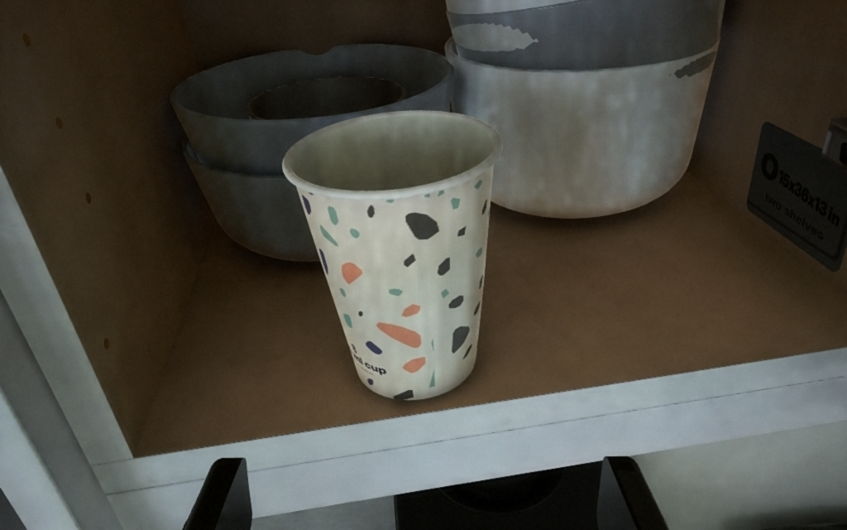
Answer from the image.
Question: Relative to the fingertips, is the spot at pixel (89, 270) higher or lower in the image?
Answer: higher

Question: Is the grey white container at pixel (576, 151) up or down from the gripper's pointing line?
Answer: up

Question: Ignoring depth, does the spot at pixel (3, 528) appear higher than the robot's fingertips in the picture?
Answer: no

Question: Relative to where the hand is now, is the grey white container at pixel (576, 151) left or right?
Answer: right

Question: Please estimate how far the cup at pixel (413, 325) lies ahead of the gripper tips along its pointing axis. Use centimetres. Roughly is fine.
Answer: 9 cm

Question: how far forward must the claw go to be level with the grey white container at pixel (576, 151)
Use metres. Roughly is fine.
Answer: 0.23 m

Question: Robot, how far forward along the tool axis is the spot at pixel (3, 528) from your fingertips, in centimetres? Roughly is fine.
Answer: 8 cm

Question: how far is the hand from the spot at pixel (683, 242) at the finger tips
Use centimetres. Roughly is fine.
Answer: 28 cm

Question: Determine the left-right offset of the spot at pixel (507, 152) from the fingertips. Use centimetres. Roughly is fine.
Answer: 5 cm right

